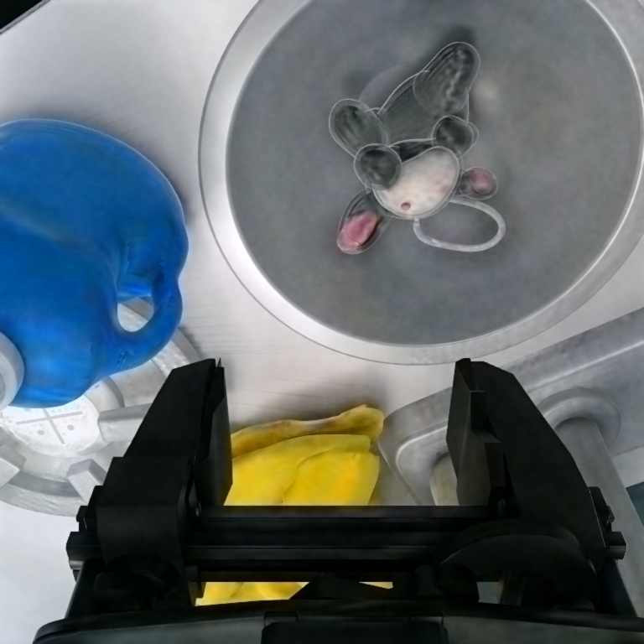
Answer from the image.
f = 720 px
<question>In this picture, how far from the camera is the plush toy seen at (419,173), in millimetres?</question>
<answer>253</answer>
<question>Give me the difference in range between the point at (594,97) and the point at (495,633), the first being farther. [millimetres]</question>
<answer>146</answer>
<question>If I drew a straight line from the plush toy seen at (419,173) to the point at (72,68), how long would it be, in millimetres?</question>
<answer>120</answer>
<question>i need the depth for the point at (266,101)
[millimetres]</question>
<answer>264</answer>
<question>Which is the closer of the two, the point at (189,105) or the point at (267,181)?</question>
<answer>point at (189,105)</answer>
